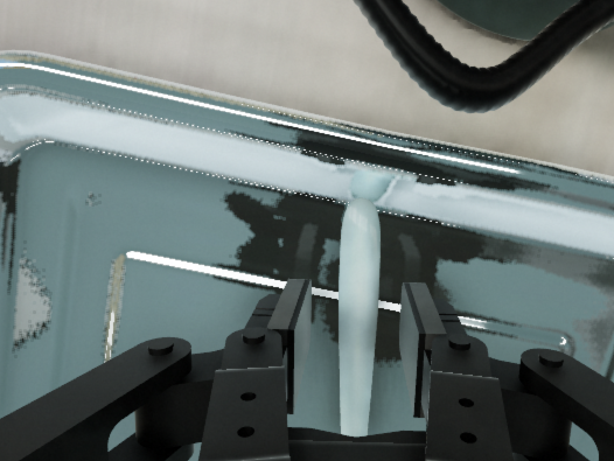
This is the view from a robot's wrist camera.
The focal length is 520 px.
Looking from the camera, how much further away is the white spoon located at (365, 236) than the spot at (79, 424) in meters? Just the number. 0.064
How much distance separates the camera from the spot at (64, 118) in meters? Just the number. 0.150
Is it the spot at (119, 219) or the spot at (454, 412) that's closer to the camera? spot at (454, 412)
